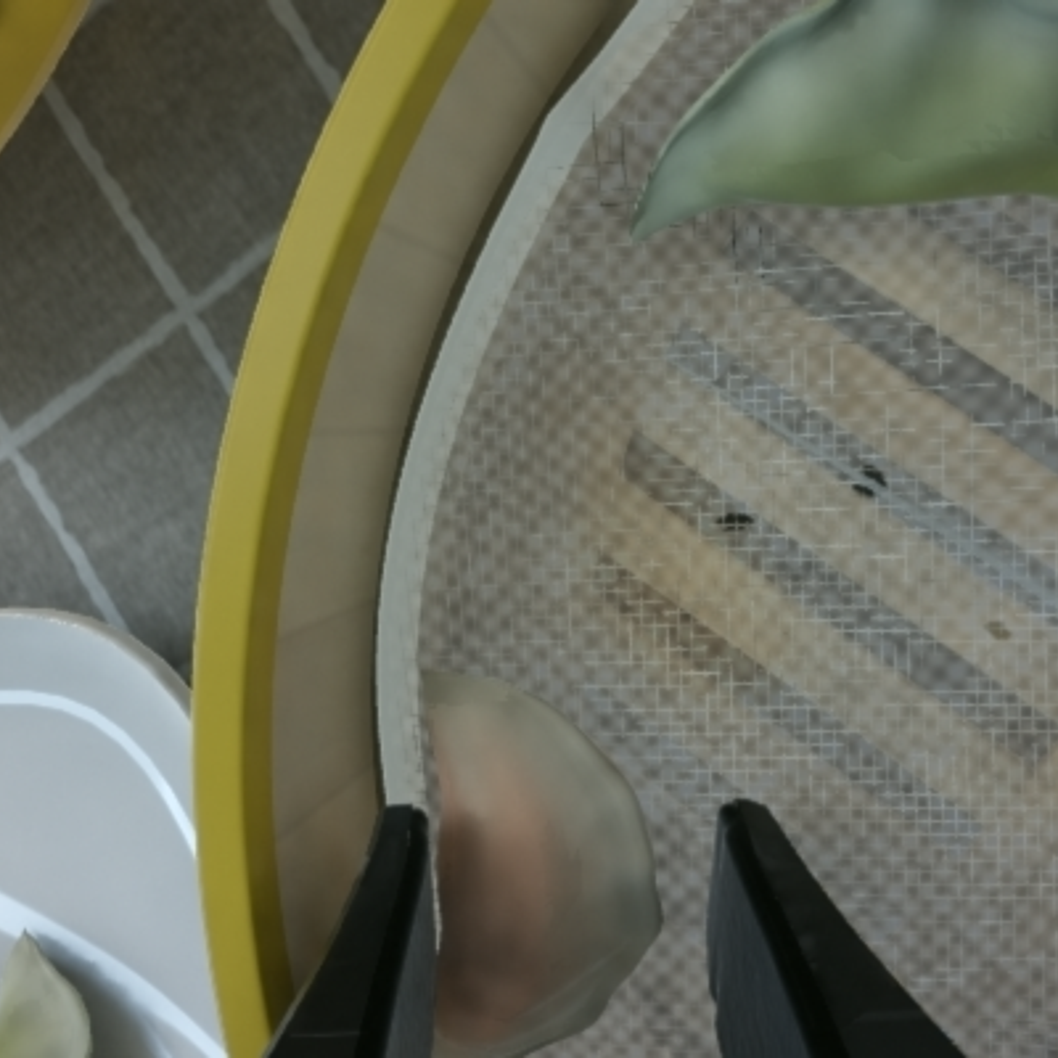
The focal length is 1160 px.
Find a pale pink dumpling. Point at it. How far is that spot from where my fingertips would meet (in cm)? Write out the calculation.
Where the fingertips would meet: pixel (571, 867), depth: about 12.5 cm
Pale pink dumpling: pixel (509, 945), depth: about 12.0 cm
Forward = object depth - fingertip depth = 12.0 - 12.5 = -0.5 cm
Right of the fingertips: about -0.7 cm
Down from the fingertips: about 0.7 cm
Distance = sqrt(forward^2 + right^2 + down^2) = sqrt((-0.5)^2 + (-0.7)^2 + 0.7^2) = 1.1 cm
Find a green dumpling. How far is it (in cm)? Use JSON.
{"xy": [871, 128], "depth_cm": 10.4}
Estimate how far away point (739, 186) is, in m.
0.112
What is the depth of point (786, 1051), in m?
0.097
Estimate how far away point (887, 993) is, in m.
0.095
